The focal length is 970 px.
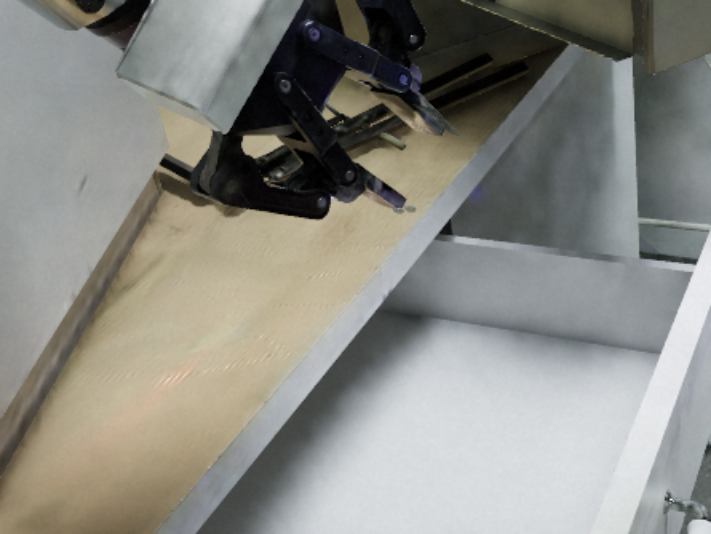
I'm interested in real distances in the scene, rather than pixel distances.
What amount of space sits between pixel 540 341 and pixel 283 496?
0.846ft

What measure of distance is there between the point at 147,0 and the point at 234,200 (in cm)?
9.4

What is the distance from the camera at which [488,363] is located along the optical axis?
81.7 cm

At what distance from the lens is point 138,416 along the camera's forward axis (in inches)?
24.17

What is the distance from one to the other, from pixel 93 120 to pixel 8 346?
7.95 inches

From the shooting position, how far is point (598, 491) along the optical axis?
67.5 cm

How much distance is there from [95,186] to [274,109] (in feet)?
1.051

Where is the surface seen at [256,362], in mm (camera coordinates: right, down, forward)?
(-64, 62, 639)

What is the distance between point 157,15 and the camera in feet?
1.022

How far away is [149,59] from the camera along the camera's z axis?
0.307 meters

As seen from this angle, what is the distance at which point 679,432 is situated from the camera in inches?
23.72

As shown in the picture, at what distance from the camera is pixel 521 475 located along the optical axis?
2.302 ft

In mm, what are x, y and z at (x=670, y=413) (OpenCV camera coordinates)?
(189, 88, 569)

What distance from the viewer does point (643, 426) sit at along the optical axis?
565 mm

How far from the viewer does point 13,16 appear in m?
0.612

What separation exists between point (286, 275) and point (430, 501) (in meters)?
0.195

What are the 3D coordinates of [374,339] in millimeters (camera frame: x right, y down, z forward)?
(18, 66, 876)

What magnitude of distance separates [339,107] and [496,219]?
0.638ft
